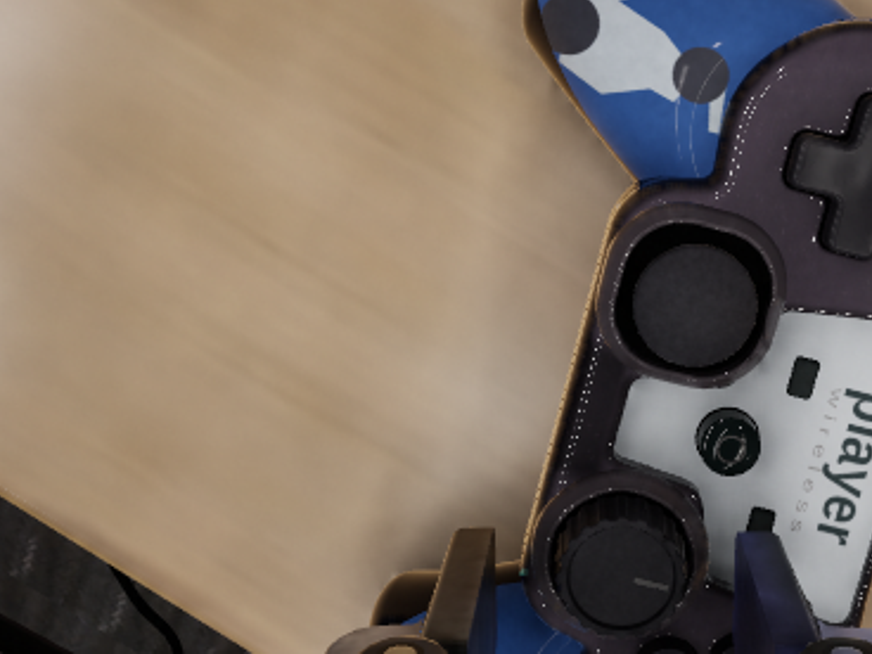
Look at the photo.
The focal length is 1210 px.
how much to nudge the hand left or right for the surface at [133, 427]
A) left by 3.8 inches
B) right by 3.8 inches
A

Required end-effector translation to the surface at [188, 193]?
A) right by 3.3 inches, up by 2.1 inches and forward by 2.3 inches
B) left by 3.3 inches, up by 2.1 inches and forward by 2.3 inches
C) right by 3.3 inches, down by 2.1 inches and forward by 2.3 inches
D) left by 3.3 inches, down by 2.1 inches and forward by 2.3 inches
B

